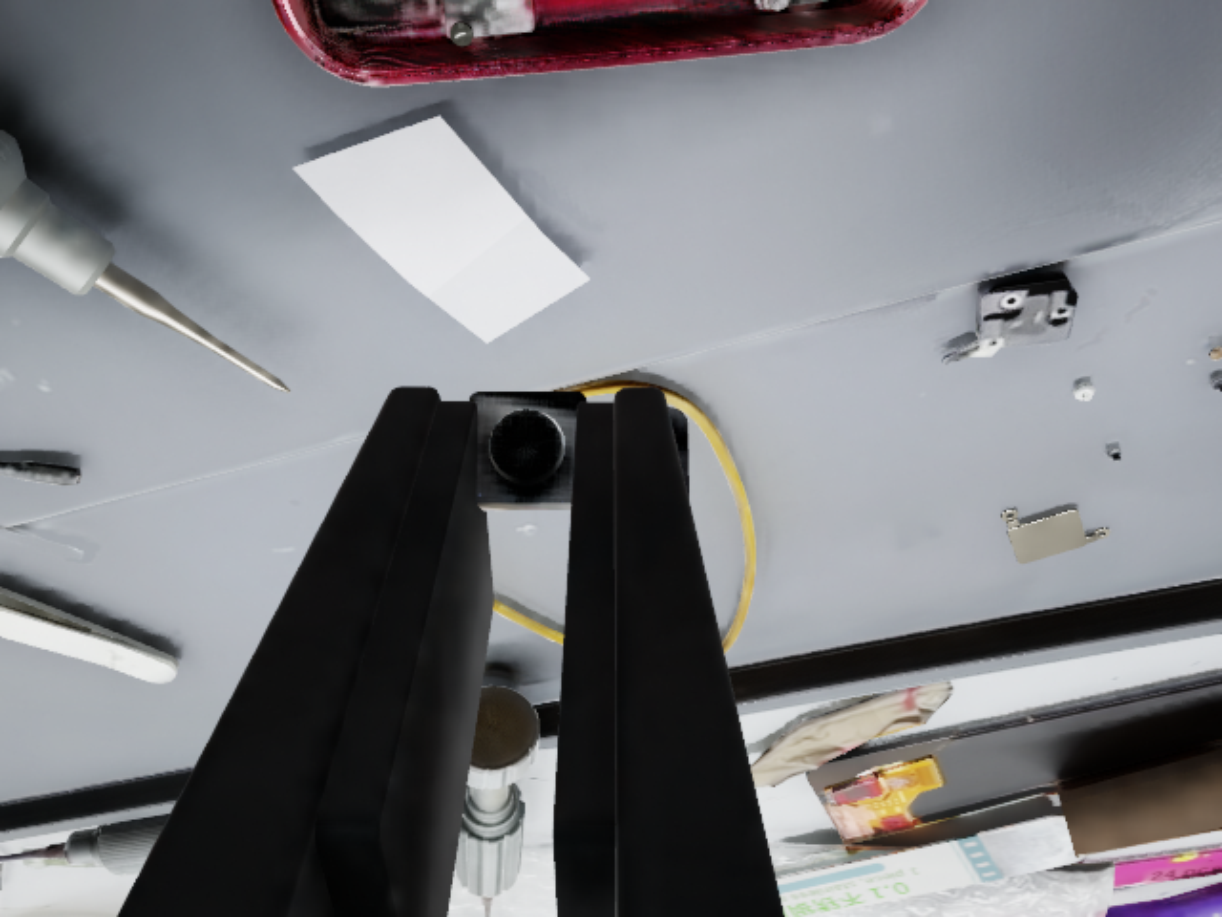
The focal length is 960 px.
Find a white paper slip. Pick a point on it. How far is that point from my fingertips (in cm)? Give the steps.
Where the fingertips would meet: at (533, 506), depth ~ 8.5 cm
White paper slip: at (434, 184), depth ~ 11.2 cm
Forward = object depth - fingertip depth = 11.2 - 8.5 = 2.7 cm
Right of the fingertips ~ -1.4 cm
Down from the fingertips ~ -3.6 cm
Straight-line distance = sqrt(forward**2 + right**2 + down**2) = sqrt(2.7**2 + (-1.4)**2 + (-3.6)**2) = 4.7 cm
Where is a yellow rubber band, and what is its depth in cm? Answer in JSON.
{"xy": [741, 501], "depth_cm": 15.2}
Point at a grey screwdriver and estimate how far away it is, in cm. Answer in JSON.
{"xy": [42, 222], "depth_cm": 10.7}
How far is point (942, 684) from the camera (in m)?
0.193
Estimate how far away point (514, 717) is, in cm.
18.0
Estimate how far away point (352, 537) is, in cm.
6.2
